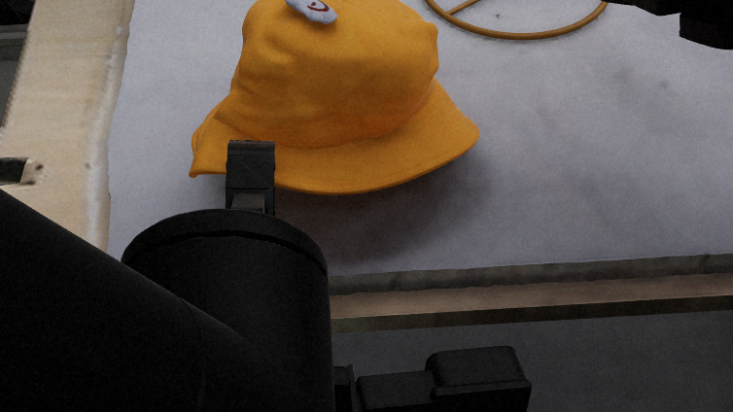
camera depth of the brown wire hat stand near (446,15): 82.7 cm
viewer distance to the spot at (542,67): 78.9 cm
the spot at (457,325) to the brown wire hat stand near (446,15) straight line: 28.0 cm
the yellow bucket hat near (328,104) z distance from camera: 59.6 cm
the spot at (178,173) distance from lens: 71.7 cm
